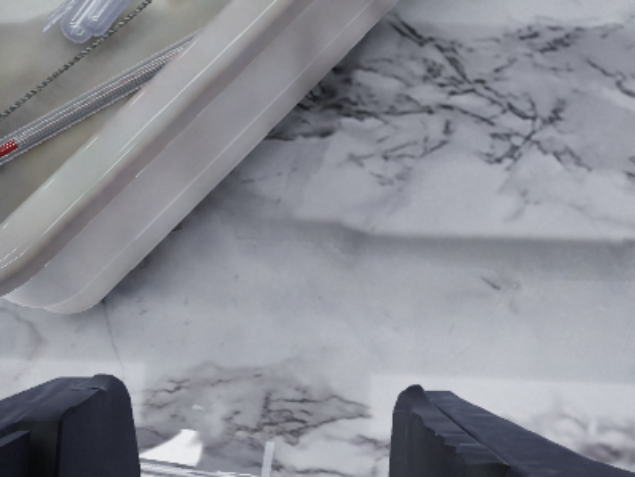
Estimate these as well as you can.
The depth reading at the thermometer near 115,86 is 44.9cm.
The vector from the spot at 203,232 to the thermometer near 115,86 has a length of 6.4cm.
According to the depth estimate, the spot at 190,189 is 41.9cm from the camera.
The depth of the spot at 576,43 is 46.3cm.
